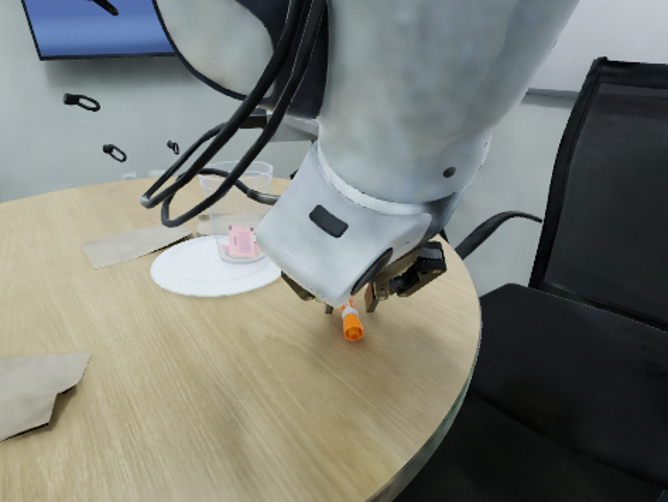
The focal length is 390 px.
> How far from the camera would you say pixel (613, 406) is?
Somewhere near 68.0 centimetres.
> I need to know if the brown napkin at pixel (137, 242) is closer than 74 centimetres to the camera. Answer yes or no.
yes
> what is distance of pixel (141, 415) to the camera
Looks like 27.9 centimetres.
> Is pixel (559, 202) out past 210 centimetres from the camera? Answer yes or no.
no
